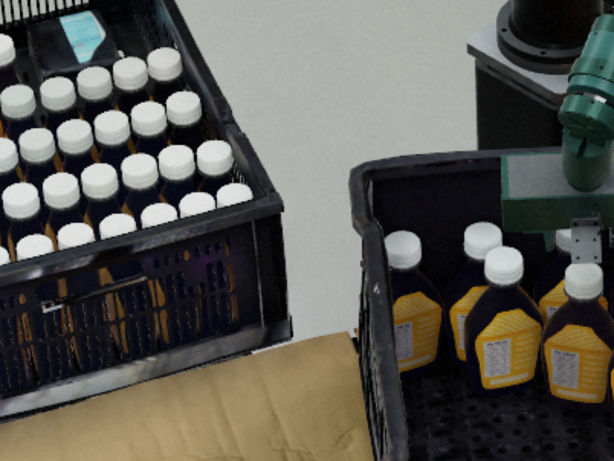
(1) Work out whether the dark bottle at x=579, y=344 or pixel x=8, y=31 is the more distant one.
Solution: pixel x=8, y=31
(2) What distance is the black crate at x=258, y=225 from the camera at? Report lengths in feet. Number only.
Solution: 8.5
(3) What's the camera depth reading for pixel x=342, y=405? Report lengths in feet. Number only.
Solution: 8.4
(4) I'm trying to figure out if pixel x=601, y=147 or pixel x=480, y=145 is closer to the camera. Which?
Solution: pixel x=601, y=147
